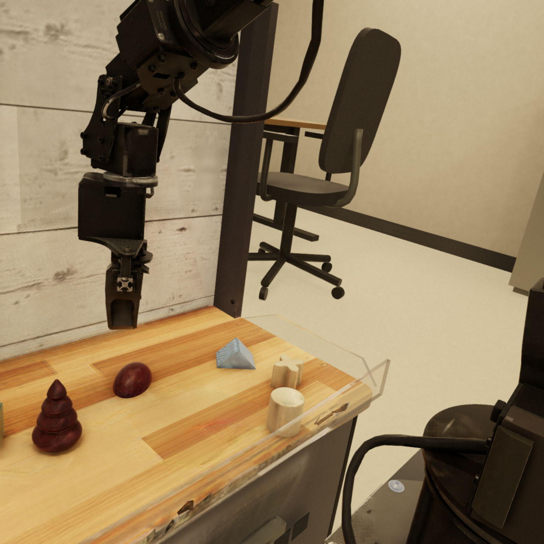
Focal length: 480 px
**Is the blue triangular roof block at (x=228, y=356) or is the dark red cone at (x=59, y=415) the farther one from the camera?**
blue triangular roof block

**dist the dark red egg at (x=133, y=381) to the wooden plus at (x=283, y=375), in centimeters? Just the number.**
13.8

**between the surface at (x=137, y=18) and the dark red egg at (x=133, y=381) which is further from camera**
dark red egg at (x=133, y=381)

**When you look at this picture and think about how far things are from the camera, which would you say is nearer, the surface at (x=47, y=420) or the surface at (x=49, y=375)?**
surface at (x=47, y=420)

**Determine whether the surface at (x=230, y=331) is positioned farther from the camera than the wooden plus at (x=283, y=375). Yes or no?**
yes

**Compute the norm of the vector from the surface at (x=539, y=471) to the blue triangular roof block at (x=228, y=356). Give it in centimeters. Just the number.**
34.4

